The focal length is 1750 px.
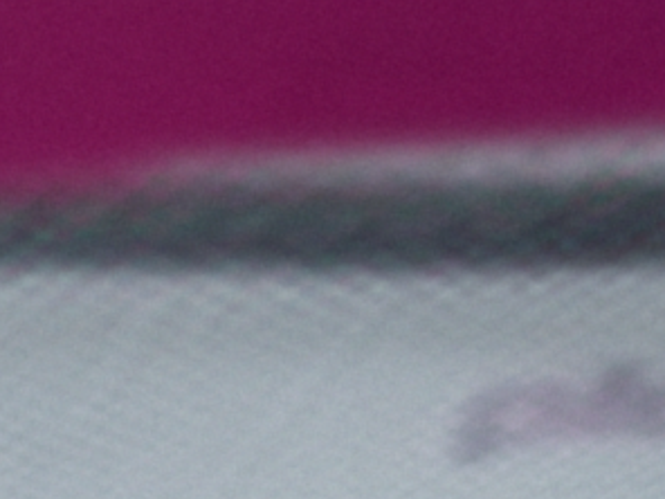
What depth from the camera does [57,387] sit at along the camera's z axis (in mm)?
53

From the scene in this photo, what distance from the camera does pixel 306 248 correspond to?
0.048 m

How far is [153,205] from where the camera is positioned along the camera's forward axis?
0.150ft

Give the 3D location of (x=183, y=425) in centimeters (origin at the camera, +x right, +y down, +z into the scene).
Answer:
(-0.5, 0.6, 5.5)

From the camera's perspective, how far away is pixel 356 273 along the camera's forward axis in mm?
49

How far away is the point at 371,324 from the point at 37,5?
17 millimetres

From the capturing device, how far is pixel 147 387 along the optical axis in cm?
5.3

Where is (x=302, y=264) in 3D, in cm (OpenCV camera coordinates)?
(-0.1, 0.0, 4.9)

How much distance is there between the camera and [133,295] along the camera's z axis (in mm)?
49

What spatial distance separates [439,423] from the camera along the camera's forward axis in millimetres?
57

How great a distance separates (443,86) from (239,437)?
0.058ft

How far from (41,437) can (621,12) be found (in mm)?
24

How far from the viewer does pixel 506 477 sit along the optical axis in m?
0.061

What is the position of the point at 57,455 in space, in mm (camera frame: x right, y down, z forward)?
(-9, 7, 56)

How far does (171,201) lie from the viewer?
4.6 centimetres
